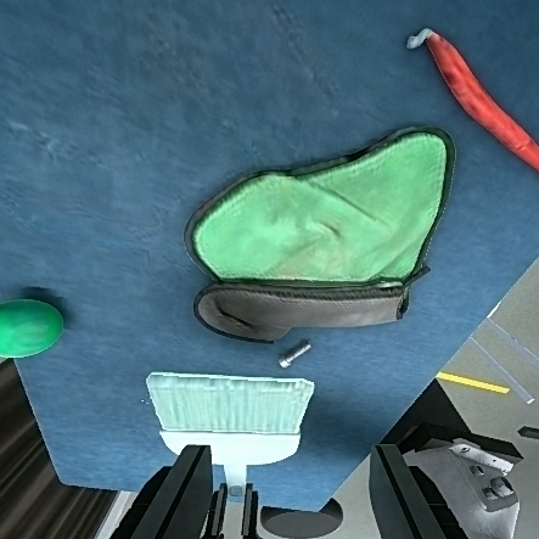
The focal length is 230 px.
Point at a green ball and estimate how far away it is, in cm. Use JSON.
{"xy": [33, 319], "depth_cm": 24.3}
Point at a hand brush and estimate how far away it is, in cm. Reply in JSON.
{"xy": [187, 400], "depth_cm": 17.4}
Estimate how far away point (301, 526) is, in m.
0.782
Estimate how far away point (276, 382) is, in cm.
17.1
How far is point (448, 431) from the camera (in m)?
0.409
